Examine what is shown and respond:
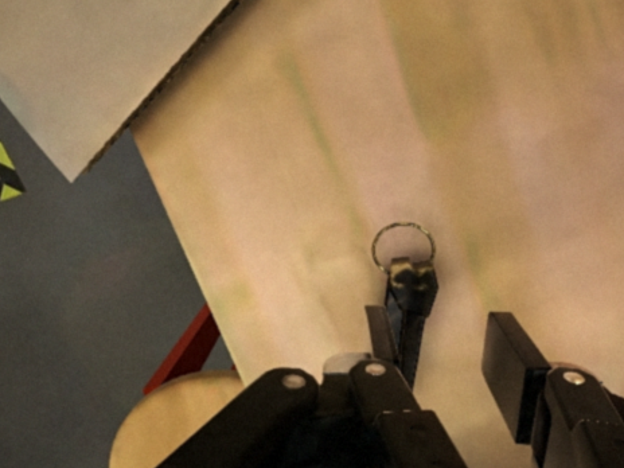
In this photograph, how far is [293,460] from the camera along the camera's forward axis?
104 mm

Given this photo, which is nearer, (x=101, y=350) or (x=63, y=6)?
(x=63, y=6)

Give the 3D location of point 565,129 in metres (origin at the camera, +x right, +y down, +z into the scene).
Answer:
(0.082, -0.034, 0.164)

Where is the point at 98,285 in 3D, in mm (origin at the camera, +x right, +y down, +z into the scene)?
(-544, 133, 1362)

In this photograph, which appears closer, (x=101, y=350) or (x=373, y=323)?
(x=373, y=323)

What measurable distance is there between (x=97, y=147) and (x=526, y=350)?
147mm

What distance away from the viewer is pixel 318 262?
0.192 metres

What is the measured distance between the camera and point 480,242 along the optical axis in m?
0.180

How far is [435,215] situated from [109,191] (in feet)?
4.019

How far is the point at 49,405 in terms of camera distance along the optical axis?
1.503 m

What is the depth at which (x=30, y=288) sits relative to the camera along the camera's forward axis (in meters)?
1.399

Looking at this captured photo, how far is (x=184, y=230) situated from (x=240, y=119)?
0.047 meters

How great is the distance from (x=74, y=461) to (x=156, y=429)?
44.37 inches

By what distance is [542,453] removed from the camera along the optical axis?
4.64 inches

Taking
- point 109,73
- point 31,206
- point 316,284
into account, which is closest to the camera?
point 109,73

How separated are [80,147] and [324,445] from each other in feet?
0.421

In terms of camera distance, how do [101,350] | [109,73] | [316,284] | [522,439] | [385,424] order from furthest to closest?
[101,350] → [316,284] → [109,73] → [522,439] → [385,424]

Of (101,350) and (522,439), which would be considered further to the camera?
(101,350)

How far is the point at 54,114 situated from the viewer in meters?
0.178

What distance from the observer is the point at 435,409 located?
203 millimetres

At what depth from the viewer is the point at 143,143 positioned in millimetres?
190

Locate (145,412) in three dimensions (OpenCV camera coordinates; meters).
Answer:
(-0.197, 0.212, 0.630)
